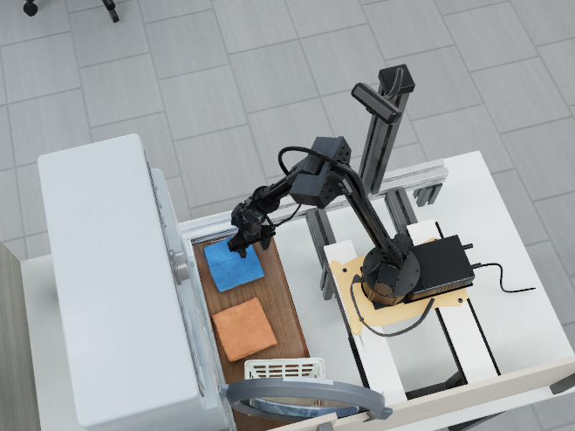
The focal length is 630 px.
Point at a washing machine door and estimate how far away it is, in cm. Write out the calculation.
Location: (302, 401)
Edge pixels: (227, 399), (384, 399)
Size in the image = 384 − 227 = 157 px
Real size ≈ 23.3 cm
Depth = focal length × real size ÷ size in the image = 630 × 23.3 ÷ 157 = 93.5 cm
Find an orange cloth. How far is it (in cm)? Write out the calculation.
Location: (243, 321)
Edge pixels: (234, 306), (253, 353)
Size in the image = √((253 − 234)² + (353 − 306)²) = 51 px
Real size ≈ 10.2 cm
Depth = focal length × real size ÷ size in the image = 630 × 10.2 ÷ 51 = 126.0 cm
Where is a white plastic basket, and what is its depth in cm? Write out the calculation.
Location: (248, 366)
Edge pixels: (244, 368), (324, 368)
Size in the image = 324 − 244 = 80 px
Real size ≈ 14.8 cm
Depth = focal length × real size ÷ size in the image = 630 × 14.8 ÷ 80 = 116.5 cm
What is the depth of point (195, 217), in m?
2.33
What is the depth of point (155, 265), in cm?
79.4
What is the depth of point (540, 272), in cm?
220.8
